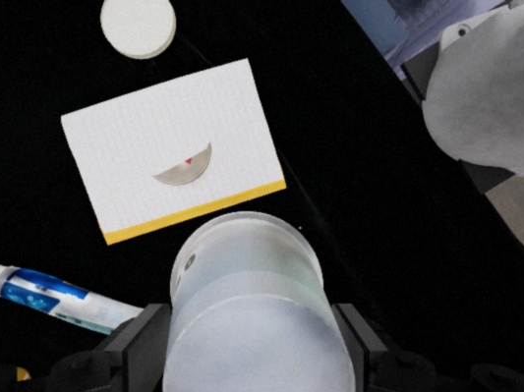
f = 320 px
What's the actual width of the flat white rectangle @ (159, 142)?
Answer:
147 mm
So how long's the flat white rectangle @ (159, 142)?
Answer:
207 mm
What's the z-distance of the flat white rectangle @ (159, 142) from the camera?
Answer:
343 mm
